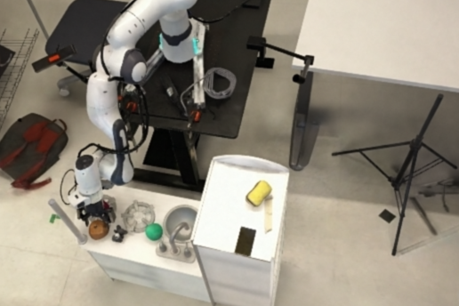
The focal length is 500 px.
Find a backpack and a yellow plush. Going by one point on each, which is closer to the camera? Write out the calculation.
Backpack: at (17, 149), depth ≈ 277.0 cm
Yellow plush: at (255, 196), depth ≈ 152.2 cm
Depths: 152.2 < 277.0
Closer: yellow plush
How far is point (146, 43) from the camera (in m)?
2.19
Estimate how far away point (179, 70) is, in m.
2.06
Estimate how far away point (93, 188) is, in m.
1.82
